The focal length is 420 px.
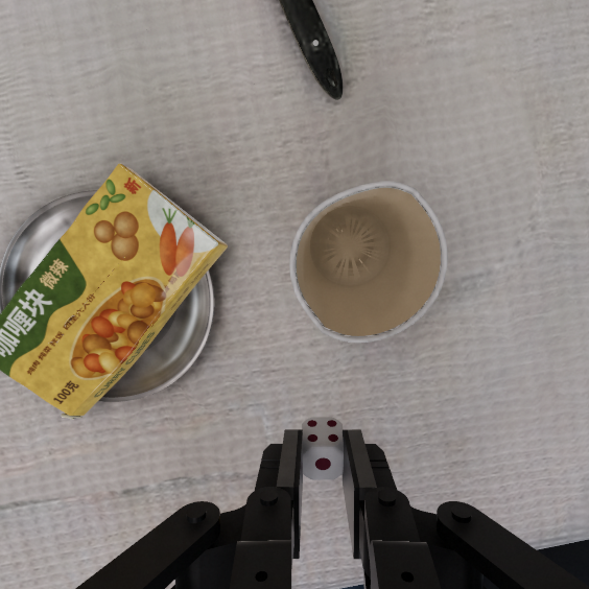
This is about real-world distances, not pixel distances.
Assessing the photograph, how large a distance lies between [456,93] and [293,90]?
10.4 cm

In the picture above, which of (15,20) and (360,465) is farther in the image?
(15,20)

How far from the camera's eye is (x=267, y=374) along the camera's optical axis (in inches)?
11.71

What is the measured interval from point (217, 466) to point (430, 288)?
0.676 ft

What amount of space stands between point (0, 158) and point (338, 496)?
1.065 feet

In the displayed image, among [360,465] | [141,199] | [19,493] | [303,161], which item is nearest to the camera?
[360,465]

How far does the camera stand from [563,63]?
0.248 meters

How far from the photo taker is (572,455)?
0.997ft

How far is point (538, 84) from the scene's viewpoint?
0.824ft

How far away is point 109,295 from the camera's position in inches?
10.00

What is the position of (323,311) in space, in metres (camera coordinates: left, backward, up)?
(-0.015, -0.216, -0.008)

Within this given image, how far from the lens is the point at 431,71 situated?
251mm

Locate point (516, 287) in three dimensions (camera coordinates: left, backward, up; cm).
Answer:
(-15.1, -28.0, 0.6)

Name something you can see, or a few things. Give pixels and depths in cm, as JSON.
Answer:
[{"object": "small white die", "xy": [324, 451], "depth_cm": 15.8}, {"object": "steel ladle", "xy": [299, 16], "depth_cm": 23.4}, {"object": "white container", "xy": [370, 293], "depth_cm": 25.3}]

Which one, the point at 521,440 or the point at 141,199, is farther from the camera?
the point at 521,440

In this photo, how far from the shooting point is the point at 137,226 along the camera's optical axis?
243 millimetres

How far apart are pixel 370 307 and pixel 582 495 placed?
0.227 meters

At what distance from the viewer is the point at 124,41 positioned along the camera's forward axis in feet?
0.830
